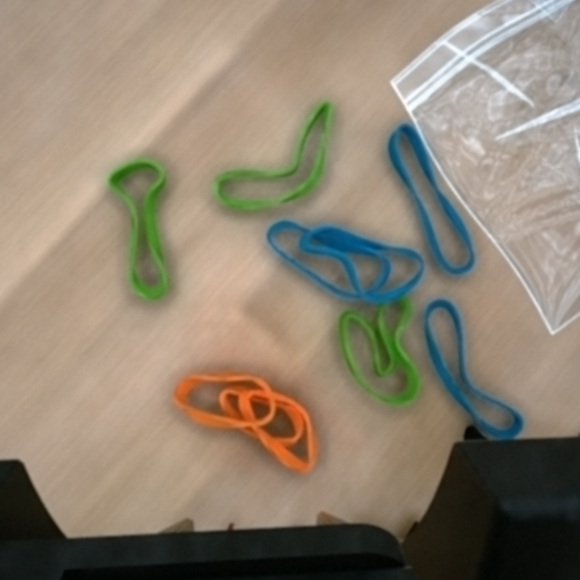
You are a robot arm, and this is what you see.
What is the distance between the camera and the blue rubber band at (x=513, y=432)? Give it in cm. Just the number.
22.3
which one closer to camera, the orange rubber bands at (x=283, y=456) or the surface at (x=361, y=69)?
orange rubber bands at (x=283, y=456)
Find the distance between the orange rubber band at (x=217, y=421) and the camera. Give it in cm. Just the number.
20.1
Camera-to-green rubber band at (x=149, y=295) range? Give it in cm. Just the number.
20.5
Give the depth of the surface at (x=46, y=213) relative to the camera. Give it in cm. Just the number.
21.5
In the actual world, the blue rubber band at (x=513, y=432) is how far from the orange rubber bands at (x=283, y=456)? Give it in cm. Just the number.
11.5
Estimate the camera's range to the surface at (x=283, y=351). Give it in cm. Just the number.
22.1
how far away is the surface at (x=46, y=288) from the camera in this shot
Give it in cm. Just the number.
21.3
